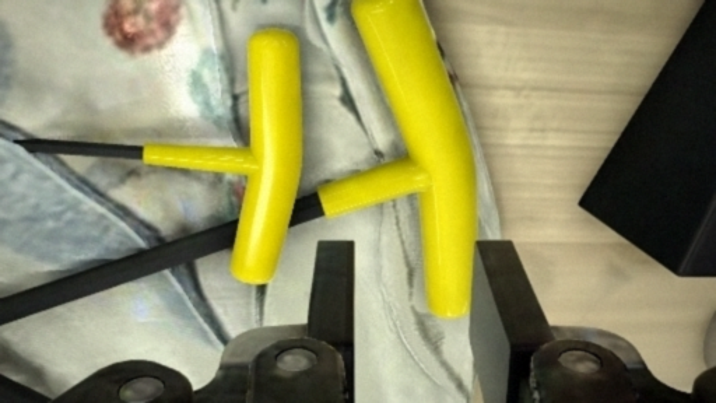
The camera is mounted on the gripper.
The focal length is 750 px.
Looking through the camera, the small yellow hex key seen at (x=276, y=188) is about 22.5 cm away.
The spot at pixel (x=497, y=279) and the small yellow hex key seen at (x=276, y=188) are 11.5 cm apart.
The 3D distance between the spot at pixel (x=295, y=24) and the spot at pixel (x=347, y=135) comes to 4.0 cm.
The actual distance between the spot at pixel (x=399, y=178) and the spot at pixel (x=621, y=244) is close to 11.1 cm.
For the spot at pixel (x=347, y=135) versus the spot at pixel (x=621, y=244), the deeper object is the spot at pixel (x=621, y=244).
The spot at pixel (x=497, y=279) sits 12.1 cm from the camera.
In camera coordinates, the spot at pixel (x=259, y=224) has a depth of 22.8 cm.
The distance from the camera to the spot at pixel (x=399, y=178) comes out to 24.3 cm.
